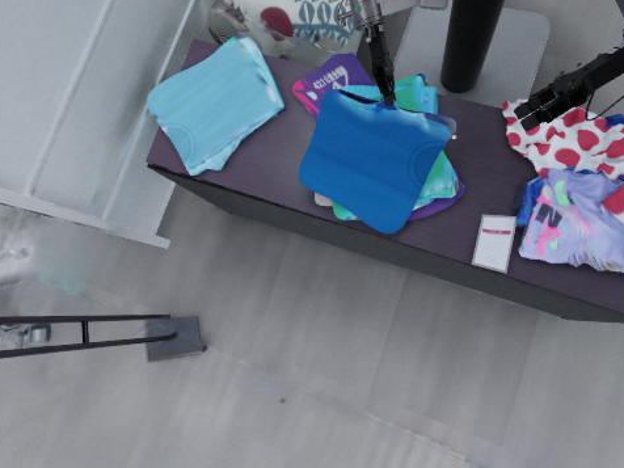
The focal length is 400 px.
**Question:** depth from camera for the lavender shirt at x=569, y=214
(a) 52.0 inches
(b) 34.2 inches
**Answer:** (b) 34.2 inches

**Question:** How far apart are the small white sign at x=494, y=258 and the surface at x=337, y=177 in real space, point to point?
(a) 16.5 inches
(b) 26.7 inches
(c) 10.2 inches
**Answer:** (a) 16.5 inches

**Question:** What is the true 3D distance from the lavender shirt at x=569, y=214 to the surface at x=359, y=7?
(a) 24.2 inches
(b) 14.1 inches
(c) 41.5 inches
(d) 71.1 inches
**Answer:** (a) 24.2 inches

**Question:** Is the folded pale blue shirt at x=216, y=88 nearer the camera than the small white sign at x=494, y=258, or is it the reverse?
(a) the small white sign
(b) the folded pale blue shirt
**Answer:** (a) the small white sign

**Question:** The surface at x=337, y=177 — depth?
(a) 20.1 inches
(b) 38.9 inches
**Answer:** (b) 38.9 inches

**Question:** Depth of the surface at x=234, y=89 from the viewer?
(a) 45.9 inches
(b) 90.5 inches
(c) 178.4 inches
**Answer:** (a) 45.9 inches

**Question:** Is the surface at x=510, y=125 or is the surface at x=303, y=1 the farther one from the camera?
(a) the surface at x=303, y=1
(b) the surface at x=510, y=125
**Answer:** (a) the surface at x=303, y=1

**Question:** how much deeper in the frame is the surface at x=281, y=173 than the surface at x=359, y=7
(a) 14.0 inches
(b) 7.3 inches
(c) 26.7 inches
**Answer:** (a) 14.0 inches

